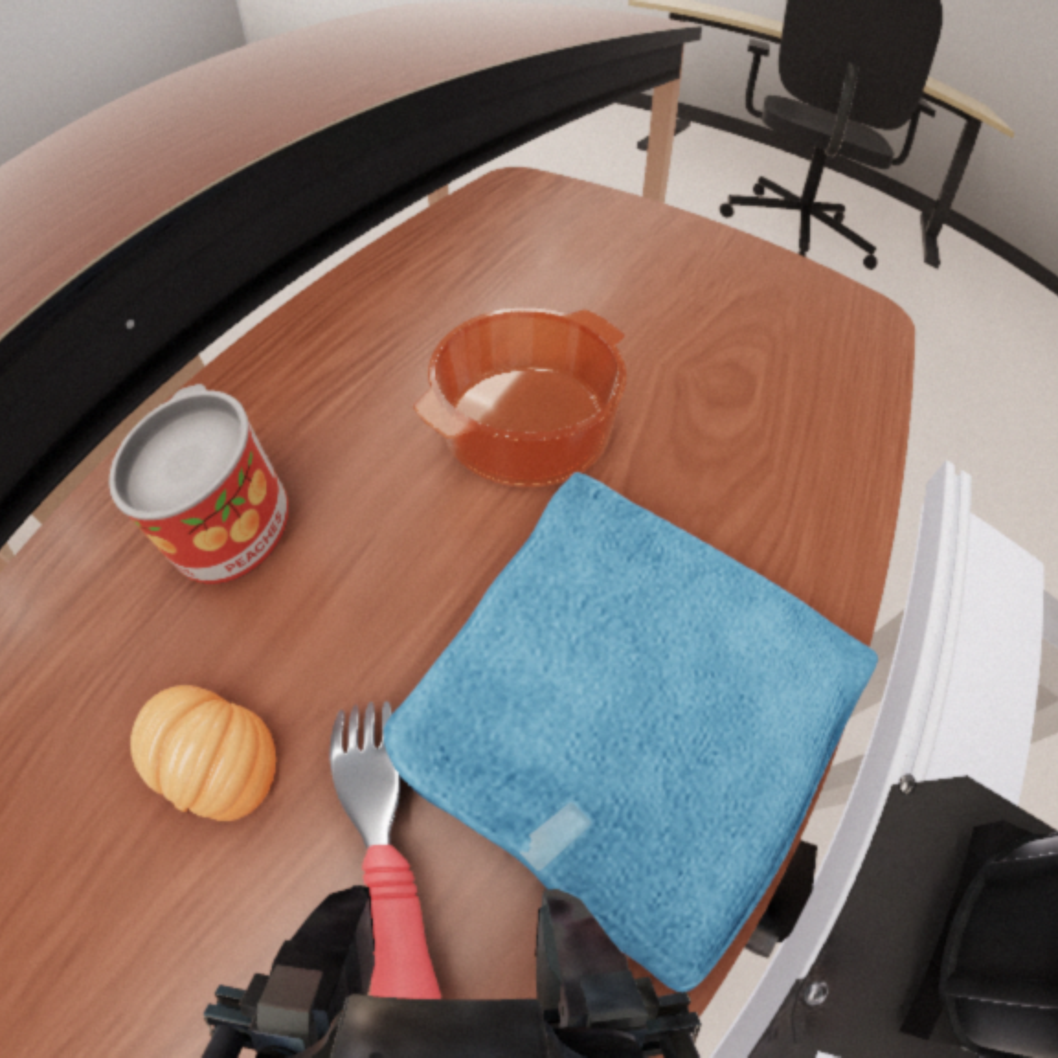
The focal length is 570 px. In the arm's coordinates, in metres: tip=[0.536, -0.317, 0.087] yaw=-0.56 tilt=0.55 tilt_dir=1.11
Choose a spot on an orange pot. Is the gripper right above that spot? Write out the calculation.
Orange pot: at (557, 425)
Going straight down, the gripper lands at: (466, 907)
Error right in the picture ~ 0.043 m
Error up in the picture ~ 0.206 m
Picture right, in the arm's axes = (cos(yaw), sin(yaw)) = (cos(-0.56), sin(-0.56)) = (0.847, -0.531)
Picture up, in the arm's axes = (-sin(yaw), cos(yaw)) = (0.531, 0.847)
Move = error right * picture right + error up * picture up = 0.043 * (0.847, -0.531) + 0.206 * (0.531, 0.847) = (0.146, 0.152) m
New position = tip + move = (0.536, -0.317) + (0.146, 0.152) = (0.682, -0.165) m
Distance to move = sqrt(0.146**2 + 0.152**2) = 0.211 m
Lined up (within 0.02 m)? 0.211 >= 0.02, so no
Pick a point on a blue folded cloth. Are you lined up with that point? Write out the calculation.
Blue folded cloth: at (614, 722)
Going straight down, the gripper lands at: (466, 907)
Error right in the picture ~ 0.051 m
Error up in the picture ~ 0.063 m
Picture right, in the arm's axes = (cos(yaw), sin(yaw)) = (cos(-0.56), sin(-0.56)) = (0.847, -0.531)
Picture up, in the arm's axes = (-sin(yaw), cos(yaw)) = (0.531, 0.847)
Move = error right * picture right + error up * picture up = 0.051 * (0.847, -0.531) + 0.063 * (0.531, 0.847) = (0.077, 0.026) m
New position = tip + move = (0.536, -0.317) + (0.077, 0.026) = (0.613, -0.291) m
Distance to move = sqrt(0.077**2 + 0.026**2) = 0.081 m
Lined up (within 0.02 m)? 0.081 >= 0.02, so no
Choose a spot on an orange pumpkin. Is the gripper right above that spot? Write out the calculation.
Orange pumpkin: at (175, 748)
Going straight down, the gripper lands at: (466, 907)
Error right in the picture ~ -0.097 m
Error up in the picture ~ 0.046 m
Picture right, in the arm's axes = (cos(yaw), sin(yaw)) = (cos(-0.56), sin(-0.56)) = (0.847, -0.531)
Picture up, in the arm's axes = (-sin(yaw), cos(yaw)) = (0.531, 0.847)
Move = error right * picture right + error up * picture up = -0.097 * (0.847, -0.531) + 0.046 * (0.531, 0.847) = (-0.058, 0.090) m
New position = tip + move = (0.536, -0.317) + (-0.058, 0.090) = (0.478, -0.227) m
Distance to move = sqrt((-0.058)**2 + 0.090**2) = 0.107 m
Lined up (within 0.02 m)? 0.107 >= 0.02, so no
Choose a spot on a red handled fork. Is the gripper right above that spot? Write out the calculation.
Red handled fork: at (403, 967)
Going straight down, the gripper lands at: (466, 907)
Error right in the picture ~ -0.019 m
Error up in the picture ~ -0.020 m
Picture right, in the arm's axes = (cos(yaw), sin(yaw)) = (cos(-0.56), sin(-0.56)) = (0.847, -0.531)
Picture up, in the arm's axes = (-sin(yaw), cos(yaw)) = (0.531, 0.847)
Move = error right * picture right + error up * picture up = -0.019 * (0.847, -0.531) + (-0.020) * (0.531, 0.847) = (-0.027, -0.007) m
New position = tip + move = (0.536, -0.317) + (-0.027, -0.007) = (0.509, -0.324) m
Distance to move = sqrt((-0.027)**2 + (-0.007)**2) = 0.028 m
Lined up (within 0.02 m)? 0.028 >= 0.02, so no
